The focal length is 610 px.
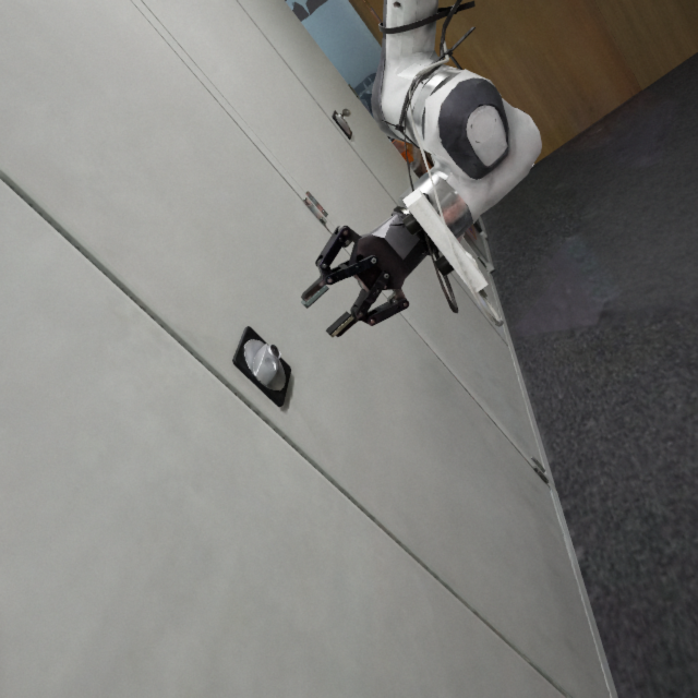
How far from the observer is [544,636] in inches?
41.19

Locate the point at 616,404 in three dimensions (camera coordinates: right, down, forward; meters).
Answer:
(0.756, 0.155, 1.711)

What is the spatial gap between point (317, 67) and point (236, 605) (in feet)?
6.23

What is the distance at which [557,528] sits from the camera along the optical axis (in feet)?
4.78

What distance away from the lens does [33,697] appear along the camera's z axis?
36.4cm

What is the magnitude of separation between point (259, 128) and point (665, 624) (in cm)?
129.5

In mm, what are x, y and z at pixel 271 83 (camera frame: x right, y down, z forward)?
(-190, -647, 1476)

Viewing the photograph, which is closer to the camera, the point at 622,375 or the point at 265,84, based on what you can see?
the point at 265,84

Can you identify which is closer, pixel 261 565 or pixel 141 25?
pixel 261 565

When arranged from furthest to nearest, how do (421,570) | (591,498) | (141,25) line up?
(591,498) → (141,25) → (421,570)

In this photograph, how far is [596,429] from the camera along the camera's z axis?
5.564ft

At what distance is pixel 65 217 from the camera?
0.61 meters

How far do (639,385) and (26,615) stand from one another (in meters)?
1.67

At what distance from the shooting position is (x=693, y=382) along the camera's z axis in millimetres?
1590

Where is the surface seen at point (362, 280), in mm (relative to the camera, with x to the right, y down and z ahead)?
(17, -84, 748)

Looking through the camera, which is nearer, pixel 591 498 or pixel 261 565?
pixel 261 565

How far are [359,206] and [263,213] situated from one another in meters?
0.56

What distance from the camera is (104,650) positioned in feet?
1.36

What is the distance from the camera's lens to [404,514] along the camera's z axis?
0.87 m

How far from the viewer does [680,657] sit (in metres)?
1.16

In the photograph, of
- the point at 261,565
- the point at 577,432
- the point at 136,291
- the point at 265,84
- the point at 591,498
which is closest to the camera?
the point at 261,565

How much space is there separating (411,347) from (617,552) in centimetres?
68.4

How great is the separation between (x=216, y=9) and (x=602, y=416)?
145.8 centimetres
